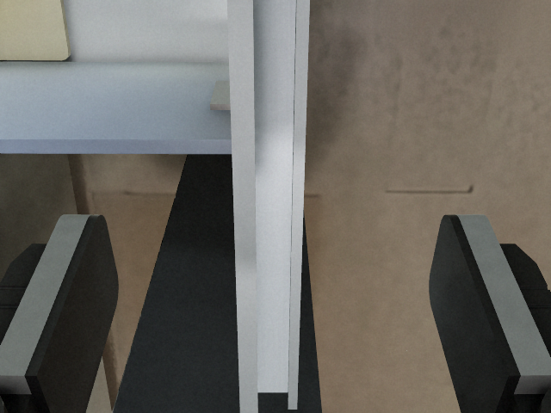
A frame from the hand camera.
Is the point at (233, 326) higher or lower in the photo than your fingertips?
lower

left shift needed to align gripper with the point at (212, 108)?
yes

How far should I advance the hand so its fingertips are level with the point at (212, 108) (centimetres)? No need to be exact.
26

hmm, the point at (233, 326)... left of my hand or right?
left

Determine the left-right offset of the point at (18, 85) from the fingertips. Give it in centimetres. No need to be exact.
left: 18

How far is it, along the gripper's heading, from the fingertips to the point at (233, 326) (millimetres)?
240

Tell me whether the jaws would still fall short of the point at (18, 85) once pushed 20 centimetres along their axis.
yes

